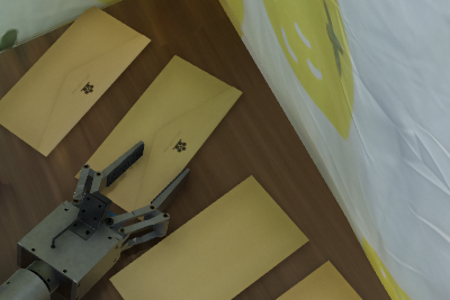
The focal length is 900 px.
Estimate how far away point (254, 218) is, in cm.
105.9
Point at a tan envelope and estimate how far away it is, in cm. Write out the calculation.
Location: (174, 264)
Edges: (182, 224), (236, 296)
Apparent size = √((236 − 182)² + (296 − 224)²) = 90 px
Physical size ≈ 10.8 cm
Distance = focal length × physical size / apparent size = 900 × 10.8 / 90 = 108.0 cm
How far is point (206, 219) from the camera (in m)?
1.067
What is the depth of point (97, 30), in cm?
121.3
